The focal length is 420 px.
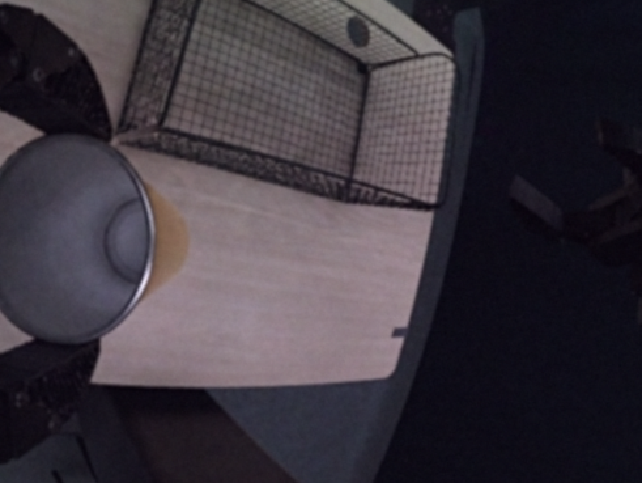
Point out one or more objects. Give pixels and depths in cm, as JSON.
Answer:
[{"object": "yellow metal cup", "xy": [75, 220], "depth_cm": 20.8}, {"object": "black wire basket", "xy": [136, 134], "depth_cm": 29.4}]

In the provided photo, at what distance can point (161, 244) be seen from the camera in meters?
0.164

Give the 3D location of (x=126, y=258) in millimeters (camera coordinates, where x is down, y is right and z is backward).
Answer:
(12, -123, -245)

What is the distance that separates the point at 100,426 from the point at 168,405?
0.115 metres

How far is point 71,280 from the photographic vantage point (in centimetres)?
19.5

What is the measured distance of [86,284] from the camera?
20.6cm

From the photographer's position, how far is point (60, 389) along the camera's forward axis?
12.2 cm

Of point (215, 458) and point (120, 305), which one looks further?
point (215, 458)

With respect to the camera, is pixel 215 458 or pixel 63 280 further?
pixel 215 458

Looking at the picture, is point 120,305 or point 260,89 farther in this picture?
point 260,89

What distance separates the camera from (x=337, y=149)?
546 mm

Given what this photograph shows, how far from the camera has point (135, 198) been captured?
0.246 meters

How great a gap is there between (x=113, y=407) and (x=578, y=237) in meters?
0.549

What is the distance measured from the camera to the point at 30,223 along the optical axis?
0.168 m

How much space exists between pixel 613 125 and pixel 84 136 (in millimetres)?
352

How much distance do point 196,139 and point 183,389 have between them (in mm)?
389

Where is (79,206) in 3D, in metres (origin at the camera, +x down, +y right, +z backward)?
(-0.019, -0.135, -0.206)

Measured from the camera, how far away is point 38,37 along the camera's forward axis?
3.72 inches
